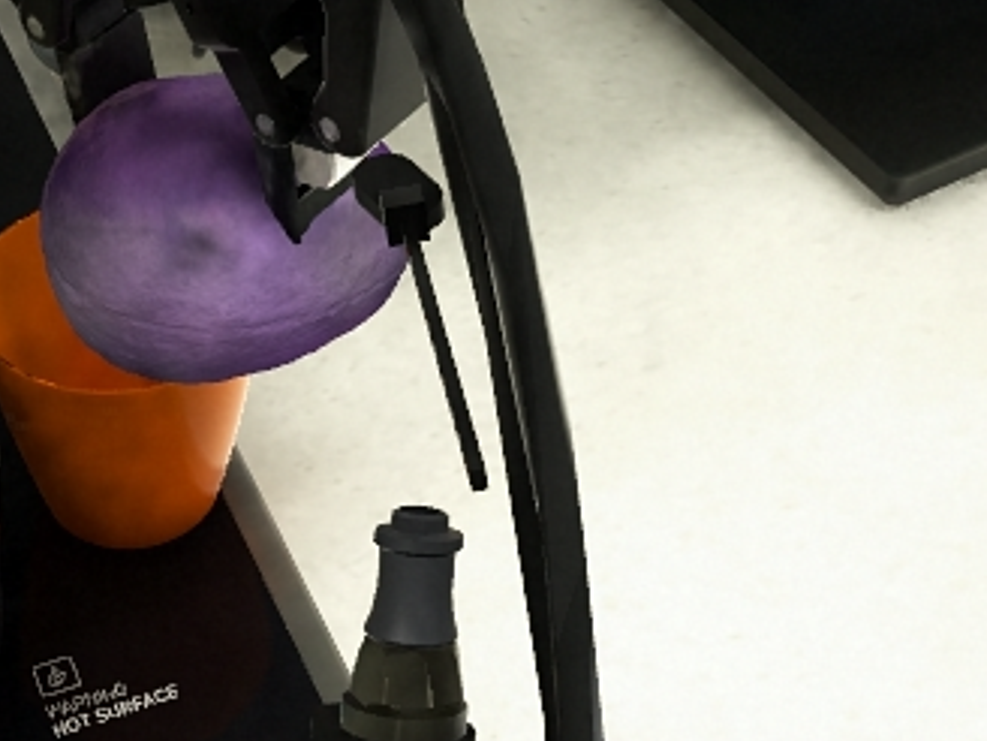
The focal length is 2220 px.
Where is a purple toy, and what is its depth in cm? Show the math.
Location: (218, 275)
Endpoints: (70, 135), (315, 352)
Size in pixels = sqrt((315 - 70)^2 + (352 - 135)^2) = 327 px
Actual size ≈ 7.2 cm
Distance from the camera = focal length * actual size / size in pixels = 2220 * 7.2 / 327 = 48.9 cm
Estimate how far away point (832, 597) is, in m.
0.630
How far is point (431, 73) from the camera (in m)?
0.214
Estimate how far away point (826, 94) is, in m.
0.773
